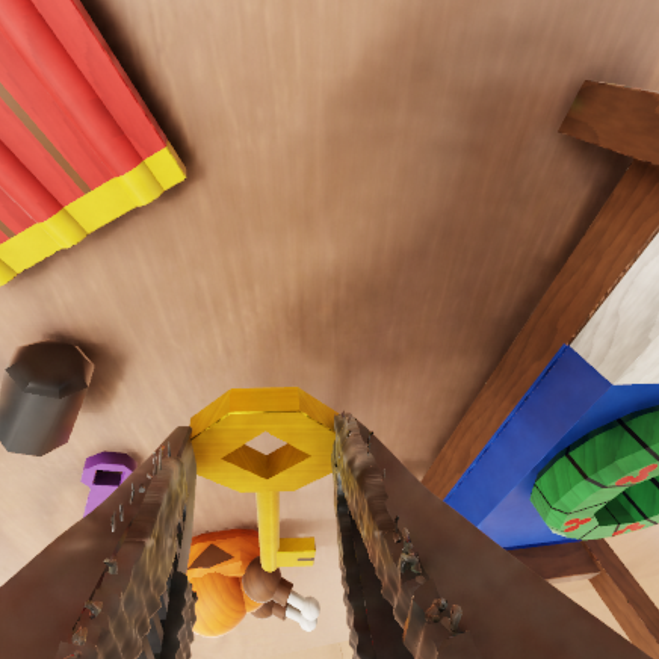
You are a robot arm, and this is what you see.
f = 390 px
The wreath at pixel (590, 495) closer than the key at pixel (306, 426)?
No
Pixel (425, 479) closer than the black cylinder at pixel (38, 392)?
No
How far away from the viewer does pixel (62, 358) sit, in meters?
0.103 m
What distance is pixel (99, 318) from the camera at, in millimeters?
110 mm
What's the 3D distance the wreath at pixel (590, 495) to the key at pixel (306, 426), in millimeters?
96 mm
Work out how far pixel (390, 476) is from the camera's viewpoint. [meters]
0.067 m
